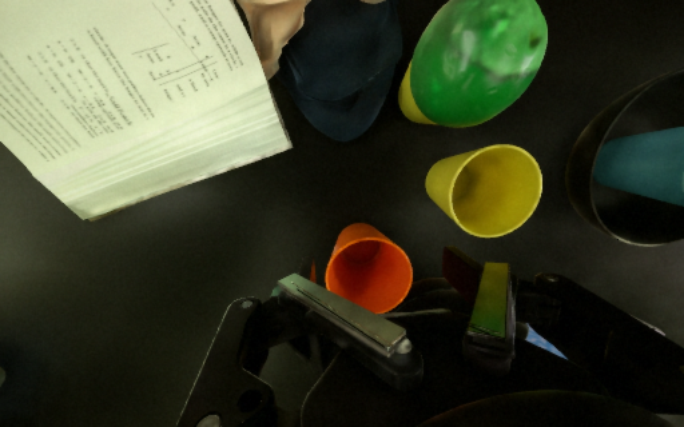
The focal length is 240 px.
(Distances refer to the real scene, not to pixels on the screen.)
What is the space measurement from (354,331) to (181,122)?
0.239 metres

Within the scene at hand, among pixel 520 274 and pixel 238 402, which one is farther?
pixel 520 274

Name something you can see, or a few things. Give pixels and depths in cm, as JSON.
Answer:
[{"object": "yellow cup", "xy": [490, 191], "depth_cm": 24.4}, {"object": "green sphere", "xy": [494, 56], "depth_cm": 12.9}, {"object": "navy blue cloth", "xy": [353, 79], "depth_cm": 22.4}]

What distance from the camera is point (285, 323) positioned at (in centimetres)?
10.4

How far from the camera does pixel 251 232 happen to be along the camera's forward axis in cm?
28.3

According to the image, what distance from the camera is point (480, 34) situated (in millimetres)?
127

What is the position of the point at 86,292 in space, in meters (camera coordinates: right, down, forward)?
(-0.320, 0.099, 0.294)

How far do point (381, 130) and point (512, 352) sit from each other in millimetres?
235

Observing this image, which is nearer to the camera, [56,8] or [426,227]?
[56,8]

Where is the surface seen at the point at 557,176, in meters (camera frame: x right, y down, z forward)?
(0.255, -0.043, 0.279)

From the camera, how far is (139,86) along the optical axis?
0.649 feet

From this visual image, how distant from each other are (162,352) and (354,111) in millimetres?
397

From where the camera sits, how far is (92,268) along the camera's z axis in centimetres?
28.7

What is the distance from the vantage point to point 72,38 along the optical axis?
178 millimetres

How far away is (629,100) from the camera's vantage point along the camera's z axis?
8.08 inches

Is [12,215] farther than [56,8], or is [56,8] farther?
[12,215]

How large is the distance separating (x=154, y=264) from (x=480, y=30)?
1.249ft

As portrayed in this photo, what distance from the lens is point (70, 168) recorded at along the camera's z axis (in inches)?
8.84
